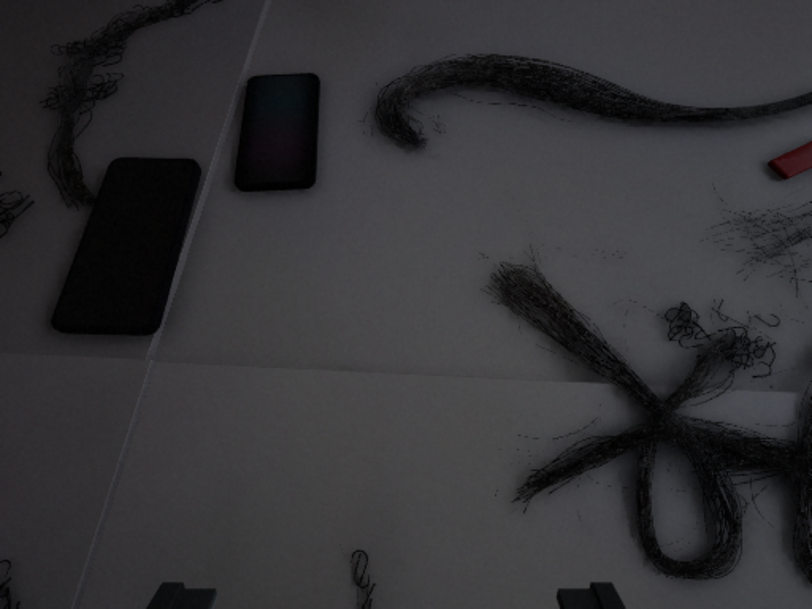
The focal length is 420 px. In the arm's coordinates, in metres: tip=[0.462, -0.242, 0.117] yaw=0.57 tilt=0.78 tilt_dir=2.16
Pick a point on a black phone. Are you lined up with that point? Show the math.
Black phone: pixel (129, 256)
Spot straight below the gripper: (403, 516)
Offset right in the picture ≈ -0.215 m
Offset up in the picture ≈ 0.183 m
Picture right, in the arm's axes = (cos(yaw), sin(yaw)) = (cos(0.57), sin(0.57)) = (0.842, 0.540)
Picture up, in the arm's axes = (-sin(yaw), cos(yaw)) = (-0.540, 0.842)
Move = offset right × picture right + offset up × picture up = -0.215 × (0.842, 0.540) + 0.183 × (-0.540, 0.842) = (-0.280, 0.038) m
New position = tip + move = (0.462, -0.242) + (-0.280, 0.038) = (0.182, -0.204) m
Distance to move = √((-0.280)² + 0.038²) = 0.283 m
Lined up (within 0.02 m)? 0.283 ≥ 0.02, so no
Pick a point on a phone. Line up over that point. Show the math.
Phone: pixel (295, 100)
Spot straight below the gripper: (403, 516)
Offset right in the picture ≈ -0.104 m
Offset up in the picture ≈ 0.355 m
Picture right, in the arm's axes = (cos(yaw), sin(yaw)) = (cos(0.57), sin(0.57)) = (0.842, 0.540)
Picture up, in the arm's axes = (-sin(yaw), cos(yaw)) = (-0.540, 0.842)
Move = offset right × picture right + offset up × picture up = -0.104 × (0.842, 0.540) + 0.355 × (-0.540, 0.842) = (-0.279, 0.243) m
New position = tip + move = (0.462, -0.242) + (-0.279, 0.243) = (0.183, 0.001) m
Distance to move = √((-0.279)² + 0.243²) = 0.370 m
Lined up to begin with (within 0.02 m)? 0.370 ≥ 0.02, so no
